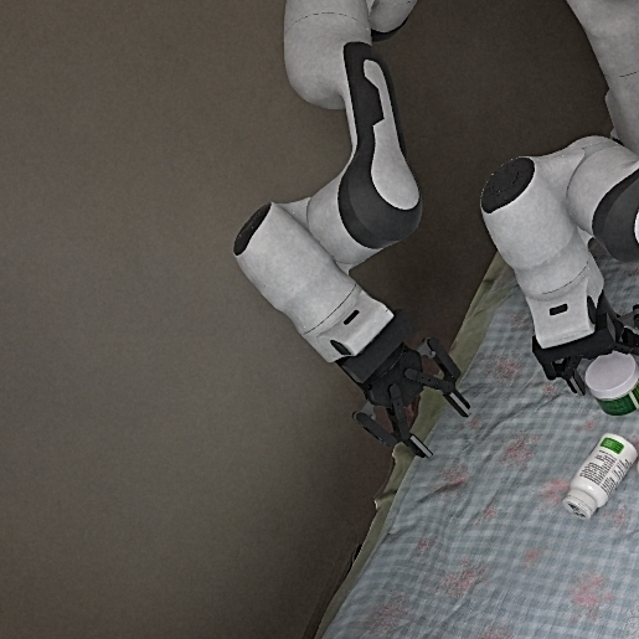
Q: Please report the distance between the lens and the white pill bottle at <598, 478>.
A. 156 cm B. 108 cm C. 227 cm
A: B
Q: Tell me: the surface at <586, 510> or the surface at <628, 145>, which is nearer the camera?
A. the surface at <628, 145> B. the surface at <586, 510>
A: B
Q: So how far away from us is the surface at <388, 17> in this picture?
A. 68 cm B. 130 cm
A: B
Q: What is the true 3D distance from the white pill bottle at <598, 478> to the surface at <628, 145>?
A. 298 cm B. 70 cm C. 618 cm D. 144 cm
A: B
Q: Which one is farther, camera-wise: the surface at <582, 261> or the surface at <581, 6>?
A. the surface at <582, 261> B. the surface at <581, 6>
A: B
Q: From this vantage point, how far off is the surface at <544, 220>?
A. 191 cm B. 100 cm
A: B
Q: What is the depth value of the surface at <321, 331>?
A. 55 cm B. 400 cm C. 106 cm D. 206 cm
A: C
